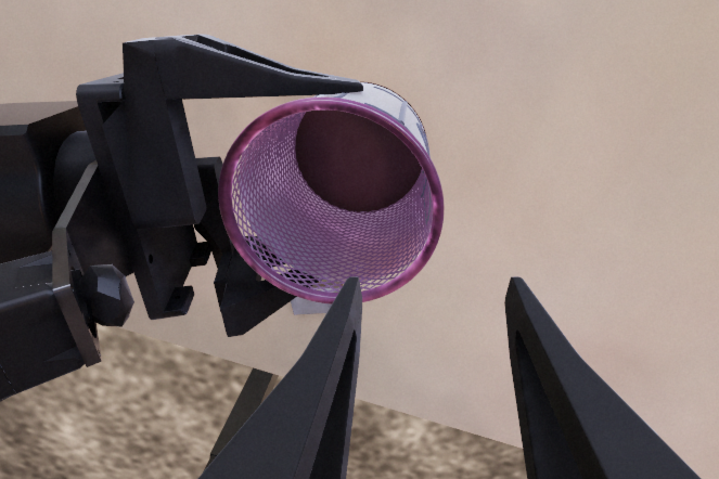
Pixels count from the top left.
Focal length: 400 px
[INFO] the purple mesh bin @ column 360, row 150 left-right relation to gripper: Left.
[INFO] remaining gripper advance to the purple mesh bin: 12.8 centimeters.
[INFO] pixel column 120, row 114 lateral displacement from the gripper axis: Left 11.1 centimeters.
[INFO] sideways alignment to pixel column 25, row 207: Left 14.6 centimeters.
[INFO] pixel column 97, row 98 lateral offset from the gripper axis: Left 11.6 centimeters.
[INFO] viewer distance to pixel column 97, row 98: 13.6 centimeters.
